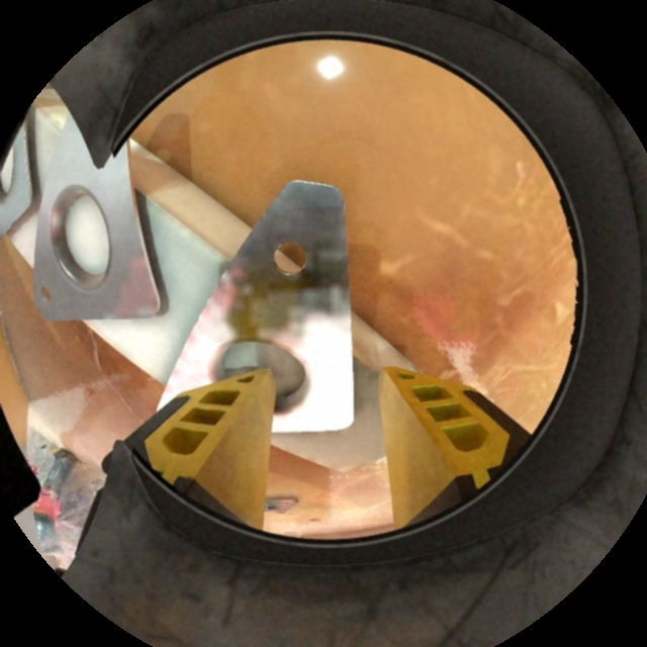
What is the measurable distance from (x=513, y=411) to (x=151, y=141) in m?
0.347

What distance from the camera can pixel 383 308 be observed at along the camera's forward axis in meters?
0.131

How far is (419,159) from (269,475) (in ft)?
1.045

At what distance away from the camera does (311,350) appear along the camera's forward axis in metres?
0.086

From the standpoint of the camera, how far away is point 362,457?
145 millimetres

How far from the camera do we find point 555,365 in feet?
0.525

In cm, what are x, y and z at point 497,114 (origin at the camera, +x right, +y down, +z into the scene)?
(8.3, -10.0, 7.0)

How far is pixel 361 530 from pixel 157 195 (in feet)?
2.237

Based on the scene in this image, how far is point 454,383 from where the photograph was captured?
0.074 metres

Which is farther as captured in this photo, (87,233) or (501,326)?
(501,326)

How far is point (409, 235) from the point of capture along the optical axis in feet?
0.356

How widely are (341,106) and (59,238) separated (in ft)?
0.435

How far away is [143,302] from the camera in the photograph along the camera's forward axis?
7.5cm

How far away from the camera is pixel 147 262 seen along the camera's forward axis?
6.8 cm

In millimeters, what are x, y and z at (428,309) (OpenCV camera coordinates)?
(58, -8, 131)

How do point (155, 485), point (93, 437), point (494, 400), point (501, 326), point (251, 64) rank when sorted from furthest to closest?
point (93, 437) → point (494, 400) → point (501, 326) → point (251, 64) → point (155, 485)

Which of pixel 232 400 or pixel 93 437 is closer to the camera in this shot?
pixel 232 400
